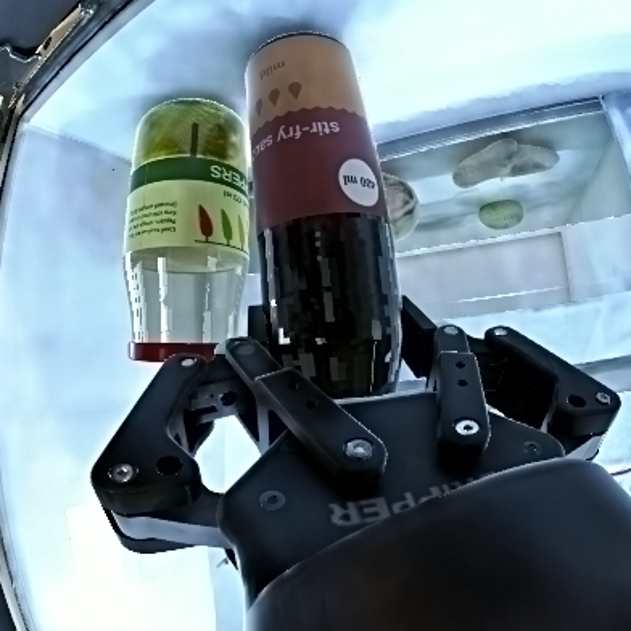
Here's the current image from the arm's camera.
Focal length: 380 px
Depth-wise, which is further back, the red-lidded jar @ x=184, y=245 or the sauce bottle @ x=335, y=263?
red-lidded jar
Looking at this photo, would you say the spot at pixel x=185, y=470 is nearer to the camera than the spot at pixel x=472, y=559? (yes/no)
No.
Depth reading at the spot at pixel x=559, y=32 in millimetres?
134
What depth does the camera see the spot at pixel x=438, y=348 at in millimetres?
120
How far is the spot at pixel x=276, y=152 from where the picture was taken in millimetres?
140
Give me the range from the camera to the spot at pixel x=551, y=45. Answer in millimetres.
145
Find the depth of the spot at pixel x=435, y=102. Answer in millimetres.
211
